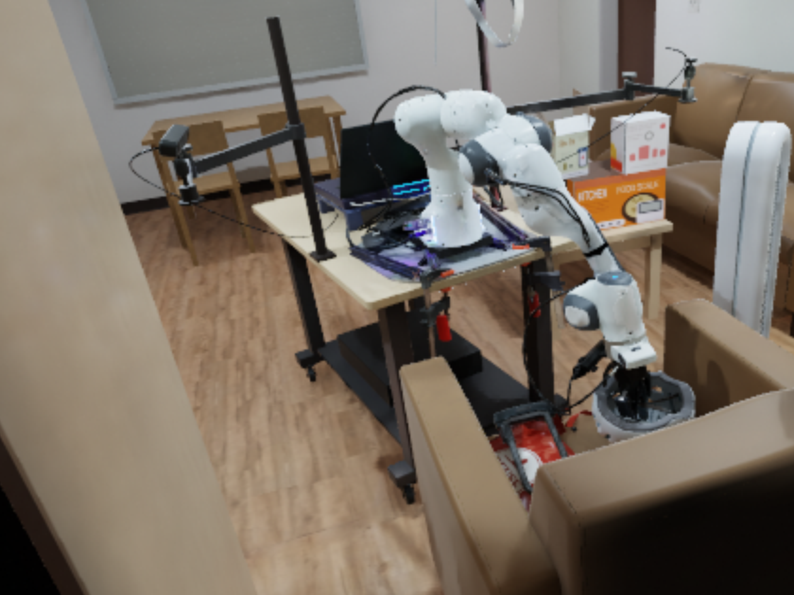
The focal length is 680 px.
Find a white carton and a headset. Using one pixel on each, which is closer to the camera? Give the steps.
White carton: pixel (628, 140), depth: about 267.7 cm
Headset: pixel (471, 4), depth: about 188.3 cm
Depths: 188.3 < 267.7
Answer: headset
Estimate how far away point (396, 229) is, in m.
2.02
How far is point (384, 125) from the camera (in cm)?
203.3
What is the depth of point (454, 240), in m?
1.85
